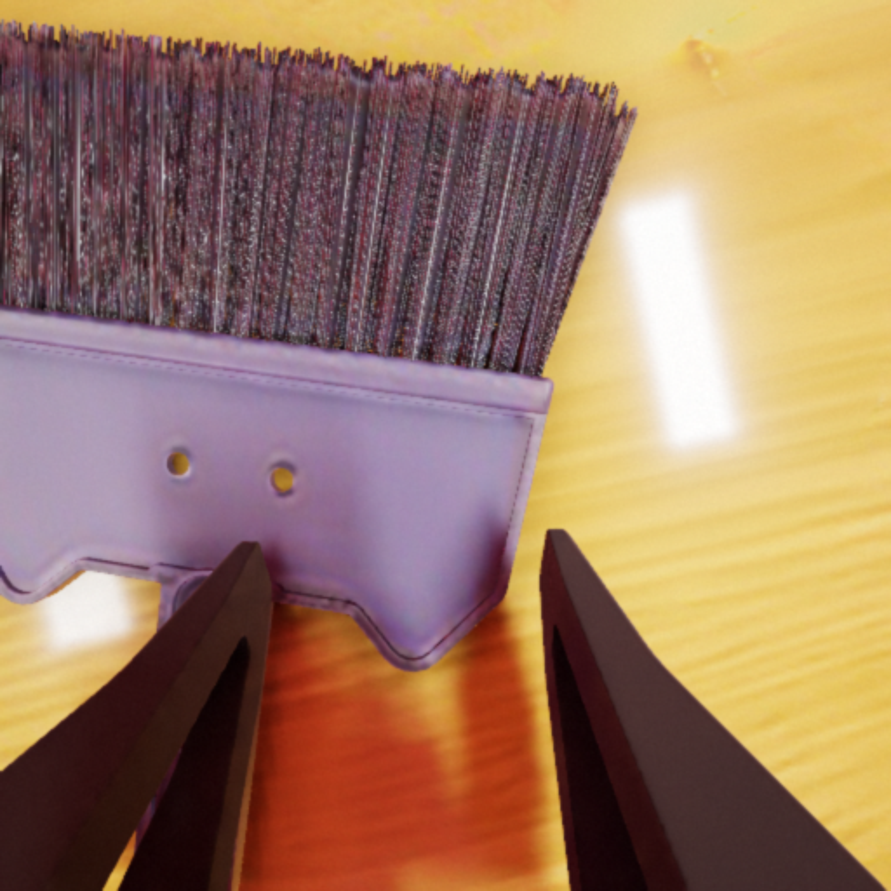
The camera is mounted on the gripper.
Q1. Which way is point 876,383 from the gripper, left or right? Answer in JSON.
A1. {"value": "right"}

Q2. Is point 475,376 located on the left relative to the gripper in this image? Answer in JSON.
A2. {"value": false}

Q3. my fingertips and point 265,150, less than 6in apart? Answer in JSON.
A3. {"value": true}

